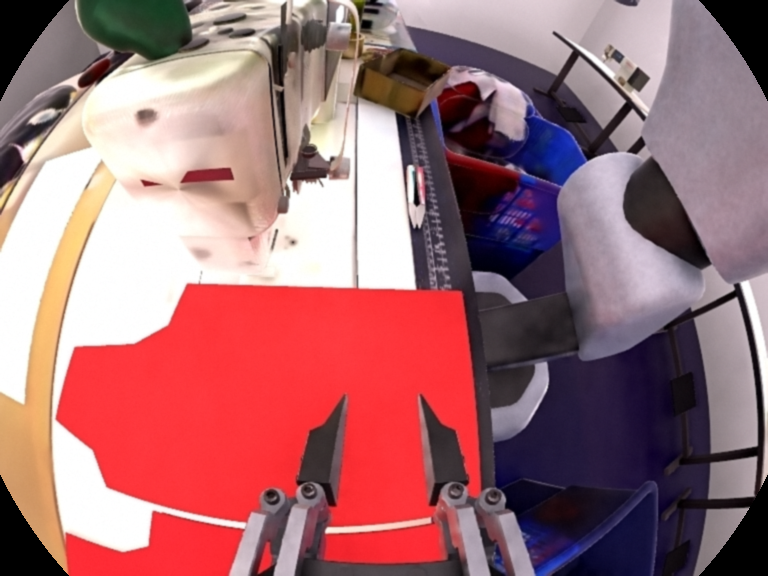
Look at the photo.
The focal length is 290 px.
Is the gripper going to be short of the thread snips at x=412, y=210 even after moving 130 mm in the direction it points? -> yes
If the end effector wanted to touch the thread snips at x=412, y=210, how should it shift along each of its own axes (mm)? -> right 34 mm, up 70 mm, forward 226 mm
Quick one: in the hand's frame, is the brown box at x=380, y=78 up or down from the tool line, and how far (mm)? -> up 272 mm
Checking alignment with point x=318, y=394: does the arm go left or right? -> left
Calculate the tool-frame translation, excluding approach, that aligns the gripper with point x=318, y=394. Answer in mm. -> left 56 mm, down 66 mm
